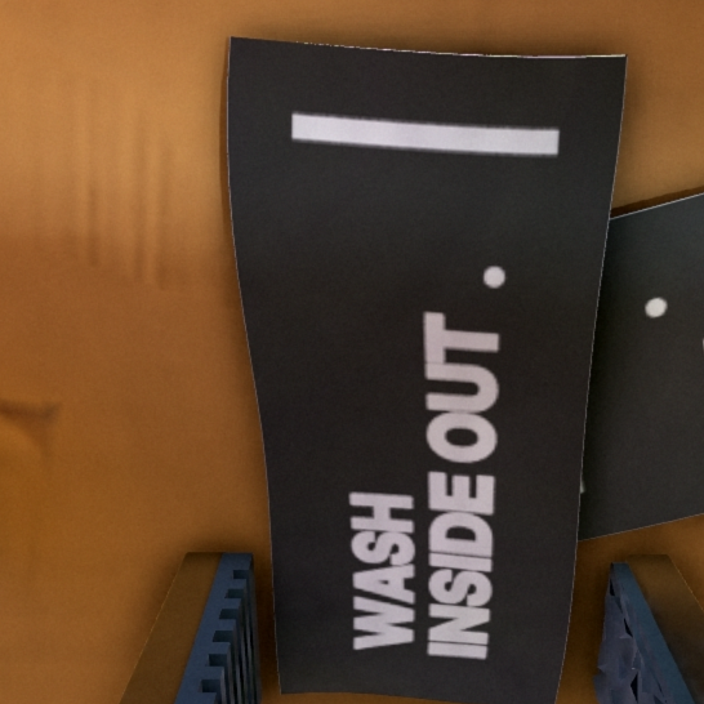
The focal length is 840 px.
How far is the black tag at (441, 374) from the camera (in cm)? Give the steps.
Actual span ≈ 3.9 cm
Endpoints: (251, 366), (589, 382)
Apparent span = √((589 - 251)² + (382 - 366)²) = 338 px
Depth = focal length · actual span / apparent span = 840 · 3.9 / 338 = 9.7 cm
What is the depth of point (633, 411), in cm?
10.2
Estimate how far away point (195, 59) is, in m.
0.090
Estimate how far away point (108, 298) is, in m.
0.099
